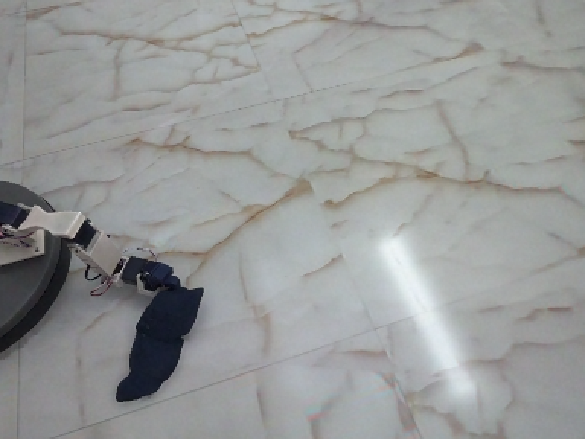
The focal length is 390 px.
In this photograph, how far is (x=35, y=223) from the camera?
579 mm

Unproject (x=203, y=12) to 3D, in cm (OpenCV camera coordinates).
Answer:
(-26.7, -61.6, 116.3)

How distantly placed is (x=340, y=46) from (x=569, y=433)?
38.73 inches

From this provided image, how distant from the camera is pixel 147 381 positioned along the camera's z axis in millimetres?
631

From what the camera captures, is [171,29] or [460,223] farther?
[171,29]

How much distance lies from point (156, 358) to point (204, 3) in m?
1.041

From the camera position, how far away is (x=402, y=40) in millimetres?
1101

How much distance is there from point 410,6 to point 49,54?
1.047m

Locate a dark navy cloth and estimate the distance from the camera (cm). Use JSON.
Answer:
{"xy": [159, 354], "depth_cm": 65.1}

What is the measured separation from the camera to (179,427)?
0.614 m

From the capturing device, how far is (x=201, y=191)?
840mm

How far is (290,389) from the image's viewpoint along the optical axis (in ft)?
2.111

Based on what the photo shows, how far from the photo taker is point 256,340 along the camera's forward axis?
68.3 centimetres

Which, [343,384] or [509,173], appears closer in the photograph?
[343,384]

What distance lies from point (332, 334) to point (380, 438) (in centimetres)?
17.1

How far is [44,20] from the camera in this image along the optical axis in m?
1.143

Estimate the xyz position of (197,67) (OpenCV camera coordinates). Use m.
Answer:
(-0.255, -0.405, 1.040)
